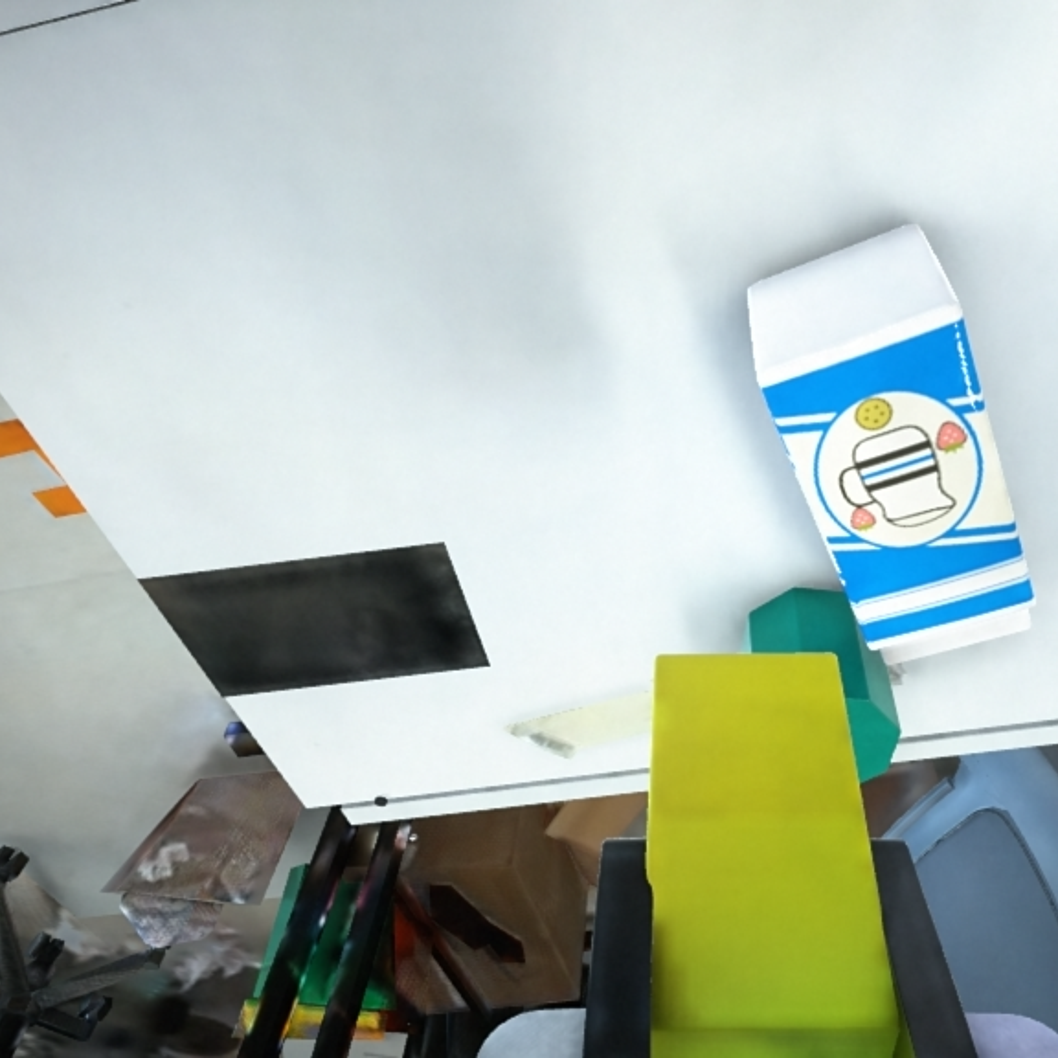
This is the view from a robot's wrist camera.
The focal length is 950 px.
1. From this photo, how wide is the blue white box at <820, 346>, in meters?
~0.04 m
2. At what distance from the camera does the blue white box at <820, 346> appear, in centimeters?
~17 cm
